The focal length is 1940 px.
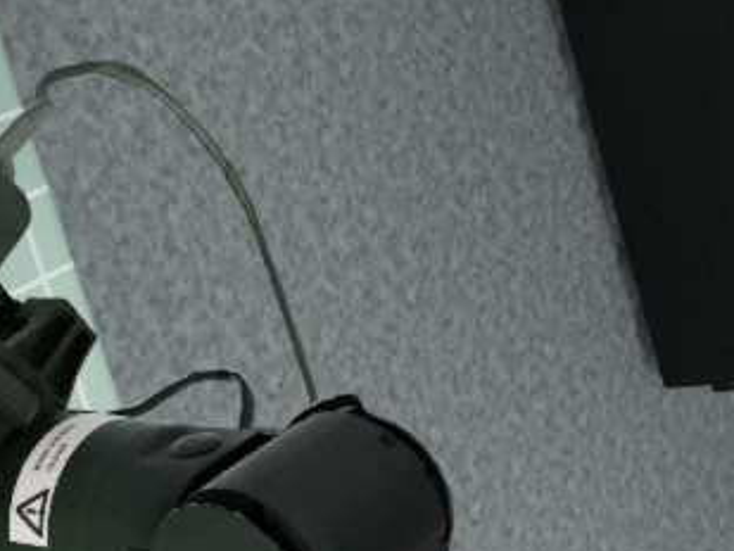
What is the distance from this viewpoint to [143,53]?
6.782 feet

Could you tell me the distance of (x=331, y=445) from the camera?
48.9cm

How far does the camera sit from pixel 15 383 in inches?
21.24

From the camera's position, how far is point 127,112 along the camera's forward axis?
2038 mm

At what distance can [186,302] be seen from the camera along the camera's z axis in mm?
2081

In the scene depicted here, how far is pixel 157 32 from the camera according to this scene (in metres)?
2.088

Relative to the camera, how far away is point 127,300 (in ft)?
6.595

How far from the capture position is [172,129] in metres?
2.090

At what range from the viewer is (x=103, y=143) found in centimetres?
200.6
